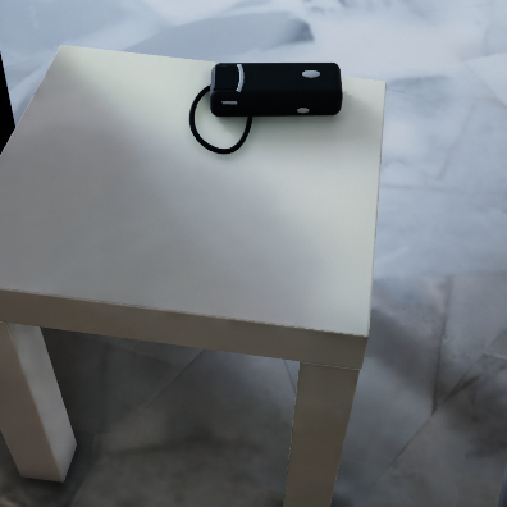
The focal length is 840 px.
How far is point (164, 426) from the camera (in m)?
0.956
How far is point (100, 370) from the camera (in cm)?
100.6
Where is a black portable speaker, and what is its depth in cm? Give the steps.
Position in the image: (238, 90)
Opposite edges: (191, 108), (341, 108)
Size in the image = 341 - 191 = 150 px
Physical size: about 14.3 cm
Depth = focal length * physical size / size in the image = 840 * 14.3 / 150 = 80.1 cm
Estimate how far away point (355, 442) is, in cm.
94.9
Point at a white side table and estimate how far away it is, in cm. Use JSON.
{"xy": [279, 254], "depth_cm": 68.0}
